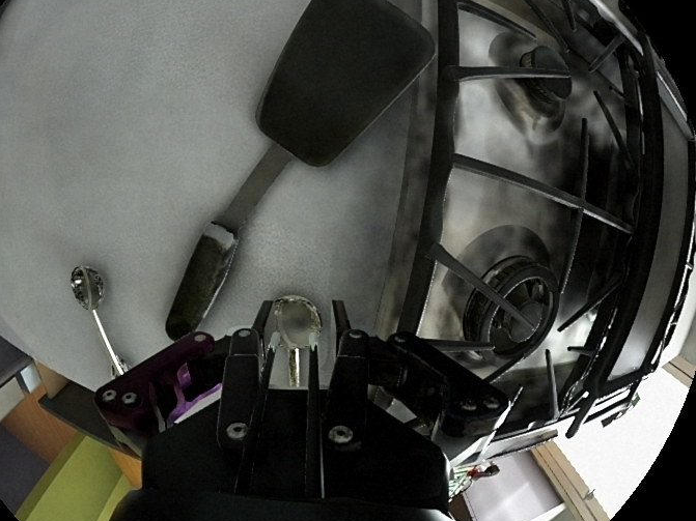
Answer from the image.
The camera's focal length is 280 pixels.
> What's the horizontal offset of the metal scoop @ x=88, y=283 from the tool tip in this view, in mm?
214 mm to the left
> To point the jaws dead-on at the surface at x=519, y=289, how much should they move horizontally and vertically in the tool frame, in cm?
21.7 cm to the right / 1.7 cm down
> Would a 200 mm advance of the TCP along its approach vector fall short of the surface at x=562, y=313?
No
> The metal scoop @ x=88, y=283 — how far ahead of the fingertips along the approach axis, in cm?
About 4.6 cm
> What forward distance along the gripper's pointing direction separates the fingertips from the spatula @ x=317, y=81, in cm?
About 2.0 cm
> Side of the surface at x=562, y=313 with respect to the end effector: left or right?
Right
